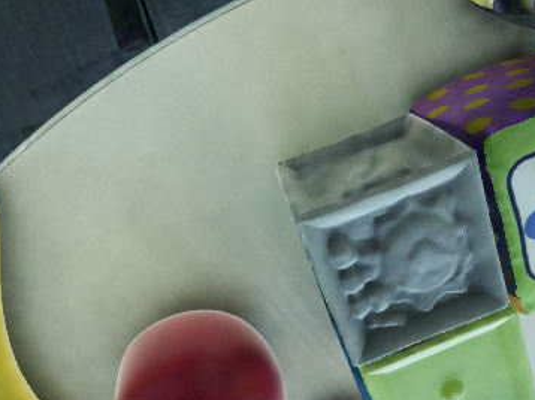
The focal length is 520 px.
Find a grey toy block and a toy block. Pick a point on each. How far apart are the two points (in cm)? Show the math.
Grey toy block: pixel (396, 238), depth ≈ 15.1 cm
Toy block: pixel (486, 361), depth ≈ 17.5 cm
Gap in the image plane ≈ 5.5 cm
Depth gap = 17.5 - 15.1 = 2.4 cm
Total distance = sqrt(gap in the image plane^2 + depth gap^2) = sqrt(5.5^2 + 2.4^2) = 6.0 cm
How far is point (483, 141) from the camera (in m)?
0.181
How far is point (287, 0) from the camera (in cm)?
22.6
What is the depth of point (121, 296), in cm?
25.7
